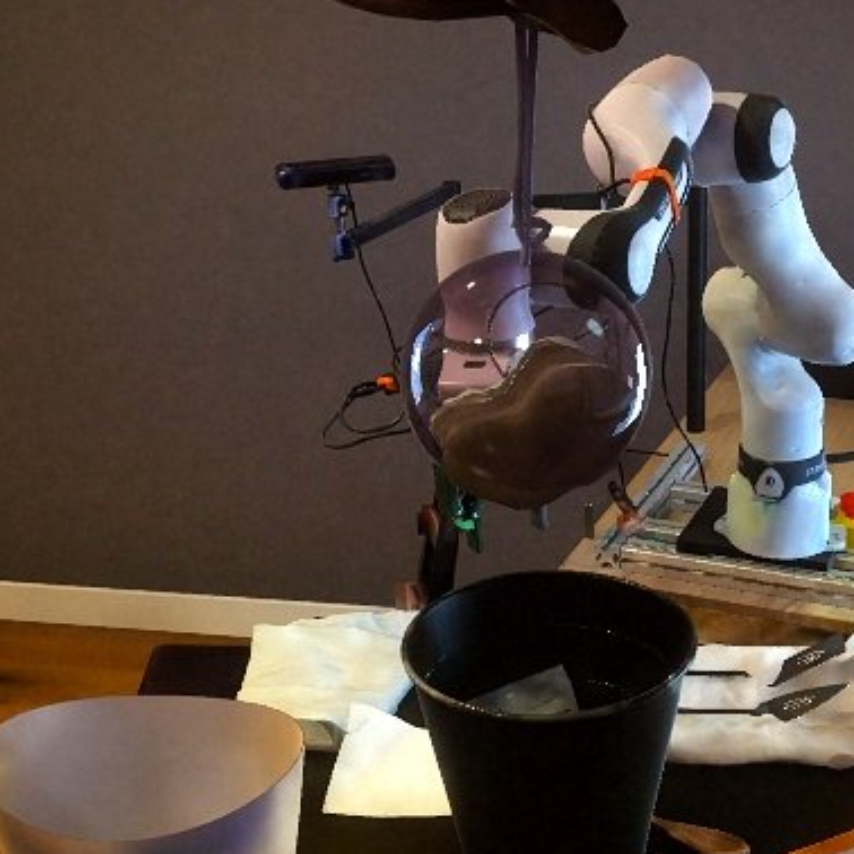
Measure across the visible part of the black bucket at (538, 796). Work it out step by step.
True span ≈ 23.2 cm
Edge pixels: (422, 715), (674, 715)
Span in pixels = 674 − 422 = 252 px
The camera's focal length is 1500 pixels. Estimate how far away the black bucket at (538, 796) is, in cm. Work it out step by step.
Distance = focal length × true span / span in pixels = 1500 × 23.2 / 252 = 138.1 cm
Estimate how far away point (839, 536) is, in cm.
211.8
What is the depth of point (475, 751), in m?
1.351
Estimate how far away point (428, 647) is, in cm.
148.2
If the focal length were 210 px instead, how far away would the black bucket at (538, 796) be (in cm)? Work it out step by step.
Distance = focal length × true span / span in pixels = 210 × 23.2 / 252 = 19.3 cm
